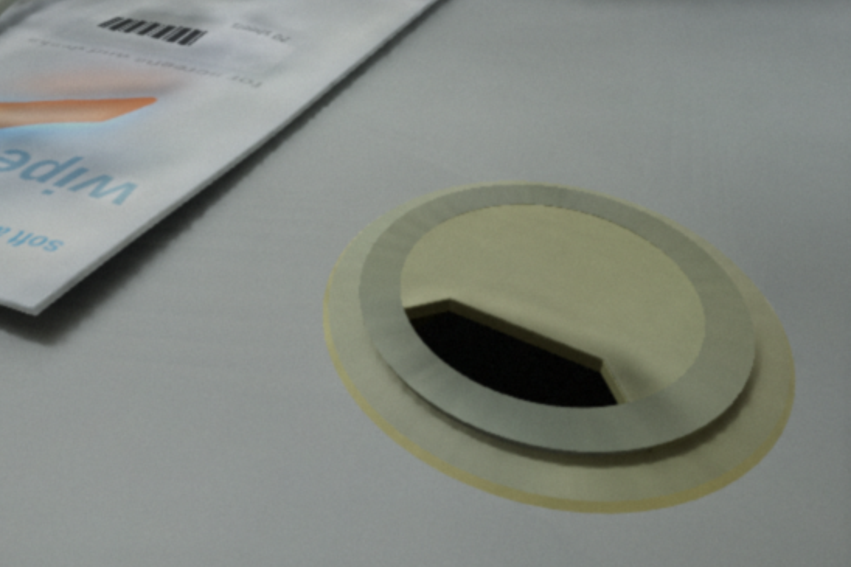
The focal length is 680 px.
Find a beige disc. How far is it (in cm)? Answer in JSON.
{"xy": [654, 294], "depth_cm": 11.0}
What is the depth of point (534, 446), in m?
0.09
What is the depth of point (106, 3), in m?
0.23
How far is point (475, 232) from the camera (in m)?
0.12
